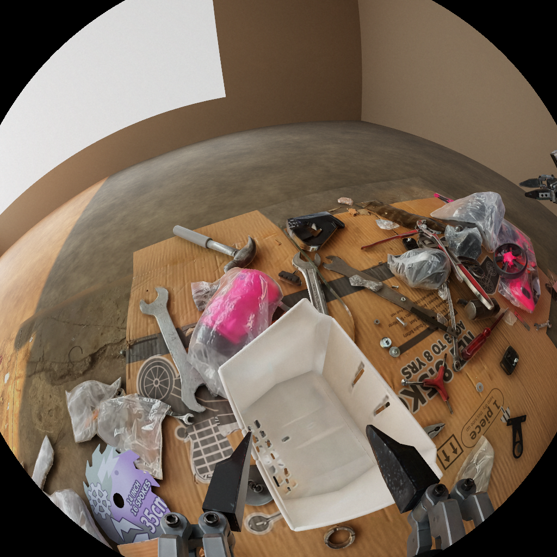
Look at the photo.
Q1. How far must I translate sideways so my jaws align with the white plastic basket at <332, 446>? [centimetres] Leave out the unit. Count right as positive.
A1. 4.5

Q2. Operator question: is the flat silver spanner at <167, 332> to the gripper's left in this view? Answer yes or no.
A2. yes

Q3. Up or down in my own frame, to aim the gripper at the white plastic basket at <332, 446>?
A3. down

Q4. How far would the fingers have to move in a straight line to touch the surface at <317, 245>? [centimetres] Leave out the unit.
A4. 39.8

